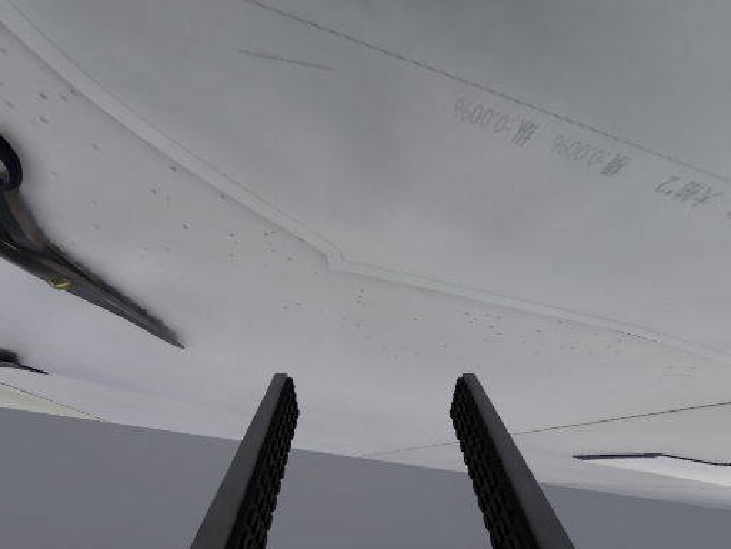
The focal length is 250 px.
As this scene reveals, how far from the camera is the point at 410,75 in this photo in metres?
0.09

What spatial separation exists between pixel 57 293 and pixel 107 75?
27.0 cm

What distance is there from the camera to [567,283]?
0.536 ft

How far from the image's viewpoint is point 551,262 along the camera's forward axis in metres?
0.15

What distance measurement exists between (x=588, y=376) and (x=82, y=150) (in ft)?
1.53

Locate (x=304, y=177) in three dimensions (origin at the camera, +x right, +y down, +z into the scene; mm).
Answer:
(-30, -48, 123)

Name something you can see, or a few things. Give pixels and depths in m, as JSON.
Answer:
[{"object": "black scissors", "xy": [32, 253], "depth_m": 0.177}]

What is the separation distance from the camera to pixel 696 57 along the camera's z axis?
79 millimetres

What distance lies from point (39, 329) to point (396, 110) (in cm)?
51.2

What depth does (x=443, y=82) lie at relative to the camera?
0.09 meters

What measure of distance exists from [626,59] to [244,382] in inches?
20.57

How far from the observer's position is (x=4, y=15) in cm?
8.6

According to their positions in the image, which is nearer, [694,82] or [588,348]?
[694,82]

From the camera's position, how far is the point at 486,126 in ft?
0.32

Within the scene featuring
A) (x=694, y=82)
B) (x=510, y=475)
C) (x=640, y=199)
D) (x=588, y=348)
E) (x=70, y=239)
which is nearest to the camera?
(x=510, y=475)

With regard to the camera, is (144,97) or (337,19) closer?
(337,19)

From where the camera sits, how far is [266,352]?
12.31 inches

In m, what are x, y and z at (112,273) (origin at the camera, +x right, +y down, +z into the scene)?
(-0.215, -0.001, 0.209)
